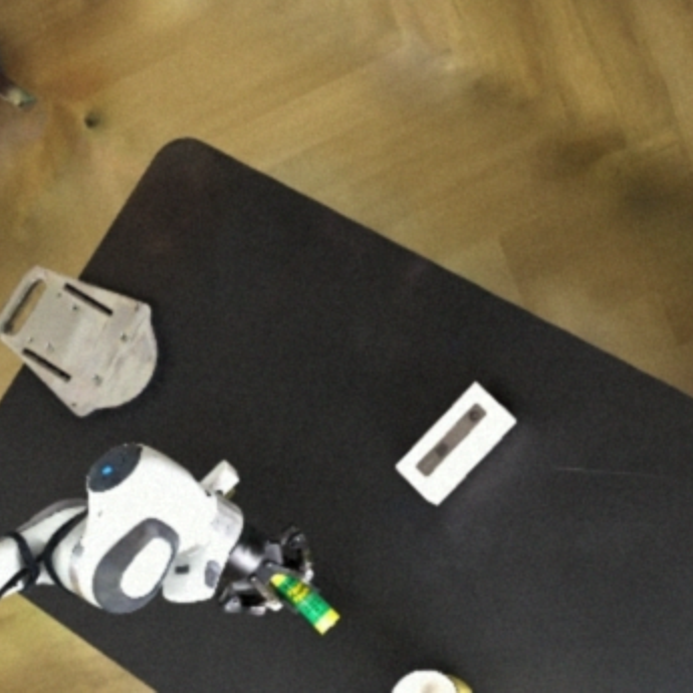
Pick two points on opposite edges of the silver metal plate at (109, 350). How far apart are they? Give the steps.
Physical size: about 17.0 cm
Opposite edges: (41, 379), (123, 295)
Apparent size = sqrt((123 - 41)^2 + (379 - 295)^2) = 117 px
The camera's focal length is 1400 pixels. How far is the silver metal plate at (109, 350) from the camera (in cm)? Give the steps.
Depth = focal length * physical size / apparent size = 1400 * 17.0 / 117 = 203.4 cm
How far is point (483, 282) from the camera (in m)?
2.74
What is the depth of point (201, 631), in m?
1.90
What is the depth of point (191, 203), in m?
2.09
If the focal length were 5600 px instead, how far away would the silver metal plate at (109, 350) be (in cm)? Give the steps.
Depth = focal length * physical size / apparent size = 5600 * 17.0 / 117 = 813.7 cm
